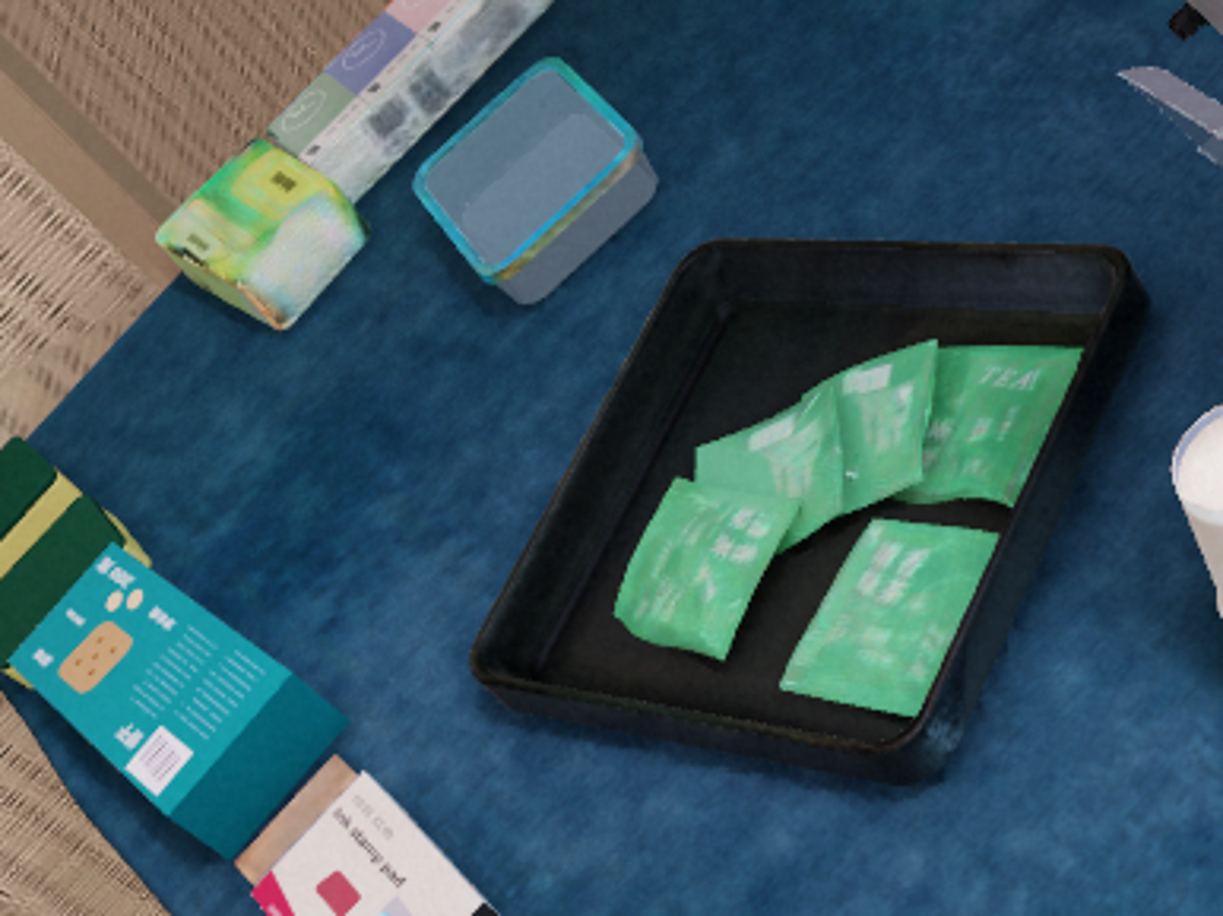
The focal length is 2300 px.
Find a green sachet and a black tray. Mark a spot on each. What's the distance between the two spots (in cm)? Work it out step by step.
Green sachet: pixel (695, 594), depth ≈ 110.2 cm
Black tray: pixel (787, 340), depth ≈ 118.3 cm
Gap across the image ≈ 14.5 cm
Depth gap = 118.3 - 110.2 = 8.1 cm
Total distance = √(gap across the image² + depth gap²) = √(14.5² + 8.1²) = 16.6 cm
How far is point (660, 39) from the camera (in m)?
1.387
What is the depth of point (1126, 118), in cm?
113.7
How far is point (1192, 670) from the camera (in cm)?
94.9
